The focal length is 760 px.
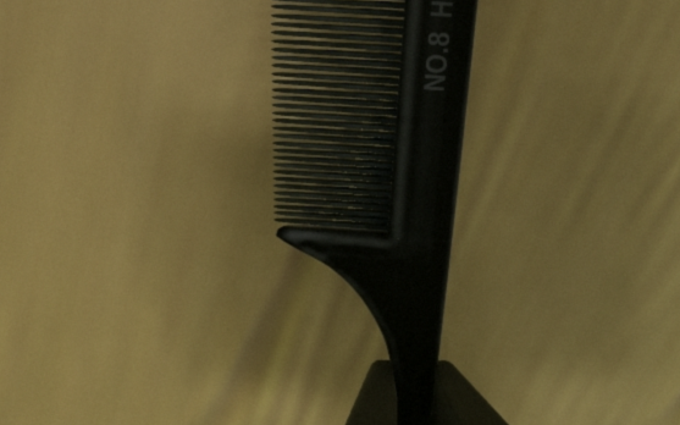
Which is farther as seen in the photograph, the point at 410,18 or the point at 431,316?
the point at 431,316

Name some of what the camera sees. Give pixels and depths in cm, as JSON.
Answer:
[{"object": "black tail comb", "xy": [376, 252], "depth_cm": 12.0}]

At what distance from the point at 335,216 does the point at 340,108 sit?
1.8 cm

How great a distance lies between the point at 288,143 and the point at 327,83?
1.1cm

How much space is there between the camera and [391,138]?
4.41 inches

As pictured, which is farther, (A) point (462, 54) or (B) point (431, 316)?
(B) point (431, 316)

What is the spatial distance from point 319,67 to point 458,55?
0.78 inches

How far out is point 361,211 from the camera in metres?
0.118

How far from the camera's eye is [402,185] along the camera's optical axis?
114 mm

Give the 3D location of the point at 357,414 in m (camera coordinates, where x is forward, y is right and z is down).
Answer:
(0.108, 0.002, 0.029)

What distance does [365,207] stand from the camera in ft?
0.386

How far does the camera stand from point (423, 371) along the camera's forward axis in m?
0.130

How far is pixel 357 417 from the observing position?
0.352 feet

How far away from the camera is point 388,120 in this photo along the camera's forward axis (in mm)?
111

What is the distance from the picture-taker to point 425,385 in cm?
13.1

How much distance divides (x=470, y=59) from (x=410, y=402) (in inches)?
2.43

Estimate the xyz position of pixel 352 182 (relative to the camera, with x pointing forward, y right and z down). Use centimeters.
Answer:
(11.6, 0.2, -0.5)
